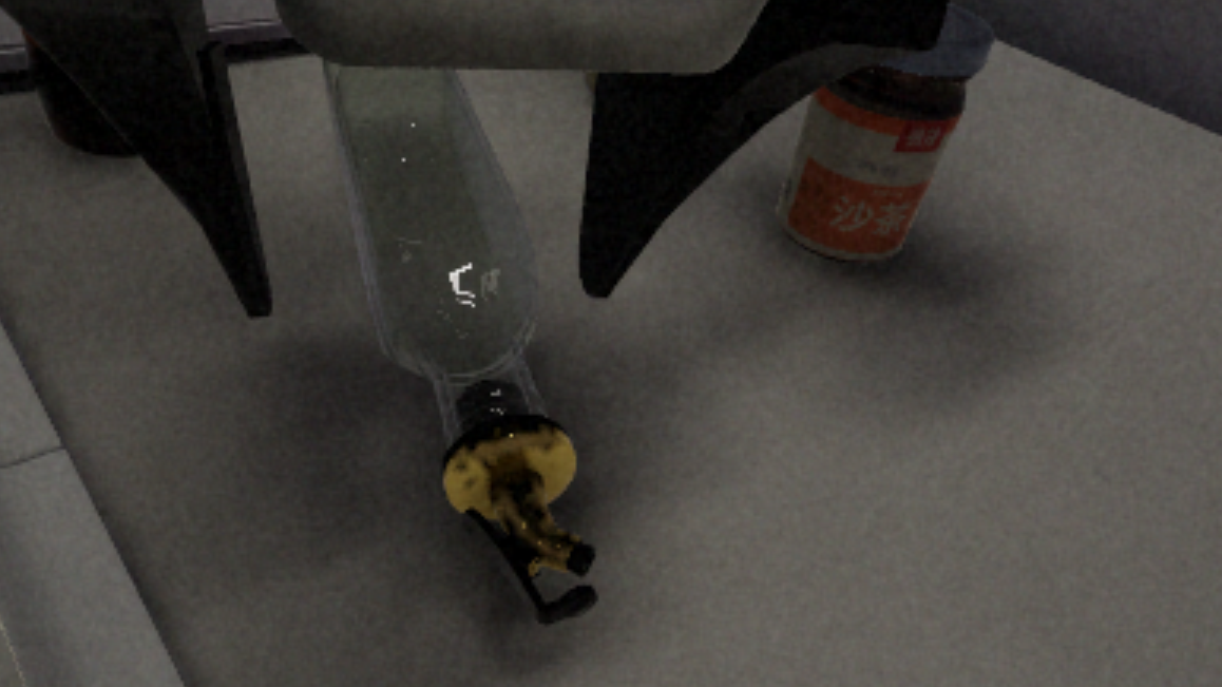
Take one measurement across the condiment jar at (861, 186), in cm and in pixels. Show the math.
True size ≈ 8.3 cm
Edges: (838, 262), (897, 70)
Apparent size = sqrt((897 - 838)^2 + (262 - 70)^2) = 201 px
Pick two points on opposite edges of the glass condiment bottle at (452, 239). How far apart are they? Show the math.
True size ≈ 5.4 cm
Edges: (357, 259), (524, 225)
Apparent size = sqrt((524 - 357)^2 + (259 - 225)^2) = 170 px
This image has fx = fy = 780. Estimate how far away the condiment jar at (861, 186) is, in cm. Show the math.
Depth = focal length * true size / apparent size = 780 * 8.3 / 201 = 32.2 cm
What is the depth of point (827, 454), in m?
0.273
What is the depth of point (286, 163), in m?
0.368
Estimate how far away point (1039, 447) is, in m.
0.288
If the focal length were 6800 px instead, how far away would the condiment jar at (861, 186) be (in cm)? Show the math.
Depth = focal length * true size / apparent size = 6800 * 8.3 / 201 = 280.8 cm
